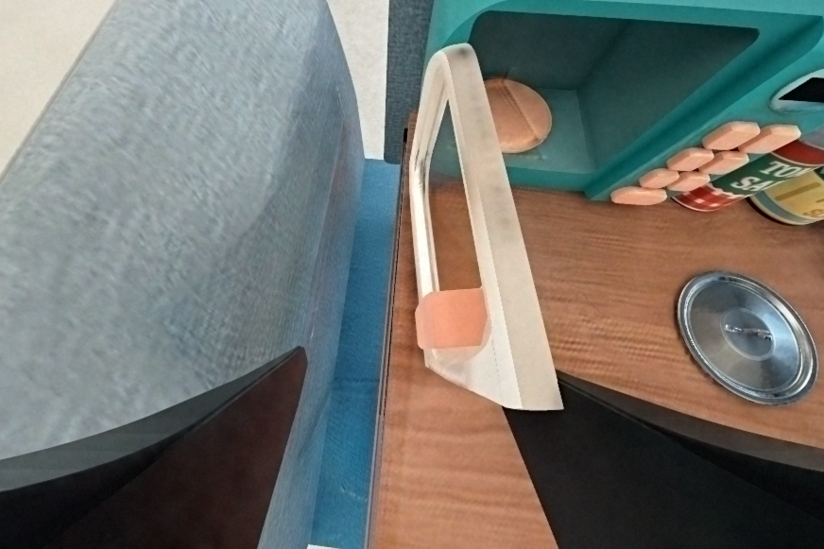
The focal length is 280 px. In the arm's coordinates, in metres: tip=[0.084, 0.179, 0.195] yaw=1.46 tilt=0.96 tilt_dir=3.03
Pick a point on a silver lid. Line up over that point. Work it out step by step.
Silver lid: pixel (763, 360)
Where the gripper would land: (387, 350)
Gap right in the picture ≈ 0.282 m
Gap up in the picture ≈ -0.007 m
Picture right, in the arm's axes = (cos(yaw), sin(yaw)) = (cos(1.46), sin(1.46)) = (0.111, 0.994)
Picture up, in the arm's axes = (-sin(yaw), cos(yaw)) = (-0.994, 0.111)
Move = gap right × picture right + gap up × picture up = 0.282 × (0.111, 0.994) + (-0.007) × (-0.994, 0.111) = (0.038, 0.280) m
Goal = tip + move = (0.084, 0.179) + (0.038, 0.280) = (0.122, 0.459) m
Length of the move = √(0.038² + 0.280²) = 0.283 m
Lined up before the move (within 0.02 m)? 0.283 ≥ 0.02, so no
